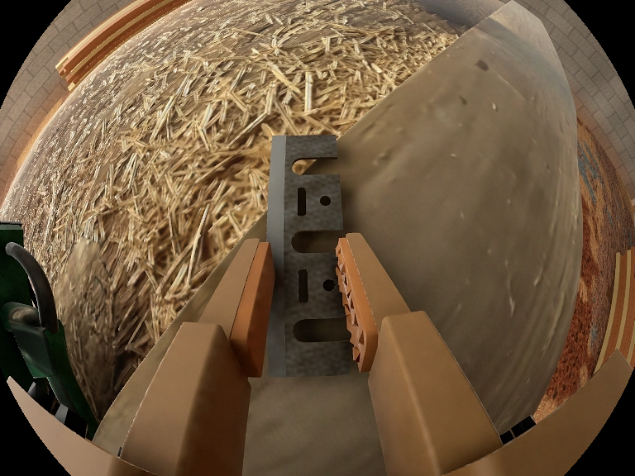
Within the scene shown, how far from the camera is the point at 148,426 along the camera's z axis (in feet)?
0.051

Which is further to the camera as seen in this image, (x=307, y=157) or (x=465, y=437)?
(x=307, y=157)

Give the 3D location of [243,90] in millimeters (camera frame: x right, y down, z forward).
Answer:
(-67, -134, 178)

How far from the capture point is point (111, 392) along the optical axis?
0.363 ft

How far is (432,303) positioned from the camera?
2.97 inches

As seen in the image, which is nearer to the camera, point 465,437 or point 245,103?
point 465,437

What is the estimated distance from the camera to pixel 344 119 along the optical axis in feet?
0.564

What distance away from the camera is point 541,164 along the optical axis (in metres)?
0.097

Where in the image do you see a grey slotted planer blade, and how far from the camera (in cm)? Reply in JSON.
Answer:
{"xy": [322, 358], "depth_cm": 6.4}

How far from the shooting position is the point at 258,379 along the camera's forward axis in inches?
2.65

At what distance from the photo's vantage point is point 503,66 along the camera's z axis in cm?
12.8

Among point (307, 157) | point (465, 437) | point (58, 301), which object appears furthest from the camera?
point (58, 301)

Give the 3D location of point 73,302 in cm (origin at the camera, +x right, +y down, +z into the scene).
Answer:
(-22.6, 5.9, 12.8)

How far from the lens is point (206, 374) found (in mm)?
24

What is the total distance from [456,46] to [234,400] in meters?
0.247

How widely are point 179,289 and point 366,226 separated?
0.425 feet

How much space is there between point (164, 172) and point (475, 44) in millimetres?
304

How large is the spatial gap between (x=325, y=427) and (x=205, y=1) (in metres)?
0.633
